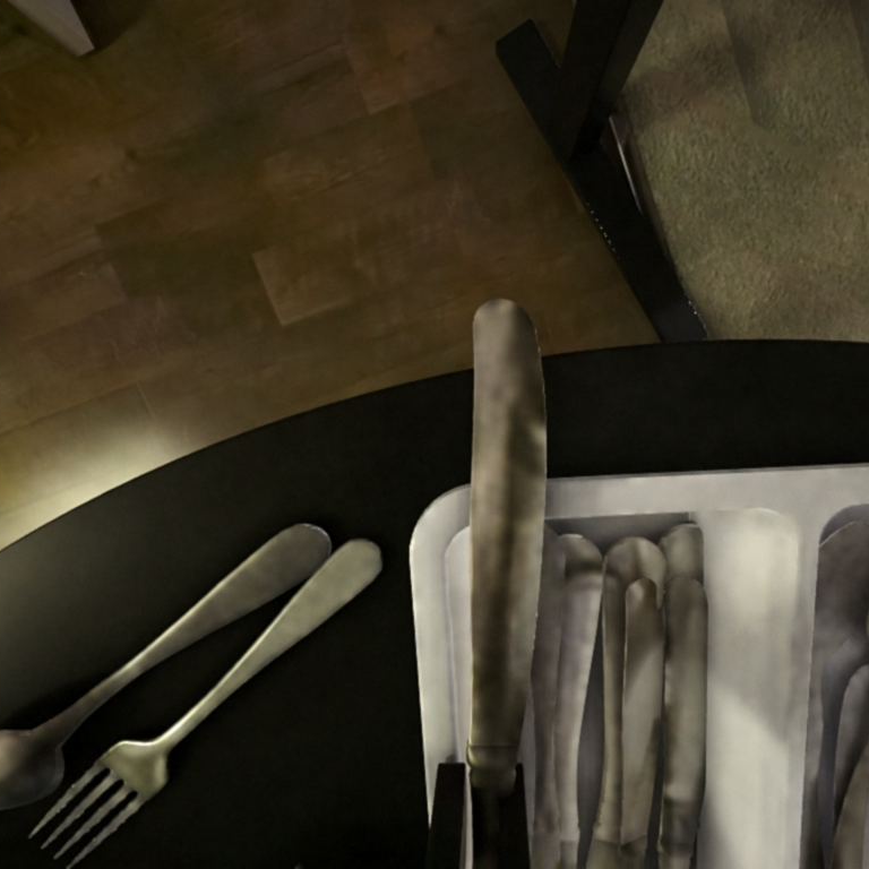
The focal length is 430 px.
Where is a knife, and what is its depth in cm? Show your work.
Pixel: (507, 478)
Opposite edges: (502, 798), (511, 301)
Size in the image = √((511 − 502)² + (798 − 301)²) = 497 px
Physical size ≈ 11.4 cm
Distance = focal length × physical size / size in the image = 430 × 11.4 / 497 = 9.9 cm
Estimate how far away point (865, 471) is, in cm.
10.4
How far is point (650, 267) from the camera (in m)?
0.83
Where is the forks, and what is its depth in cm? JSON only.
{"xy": [148, 779], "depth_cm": 16.1}
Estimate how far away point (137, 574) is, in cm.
15.4
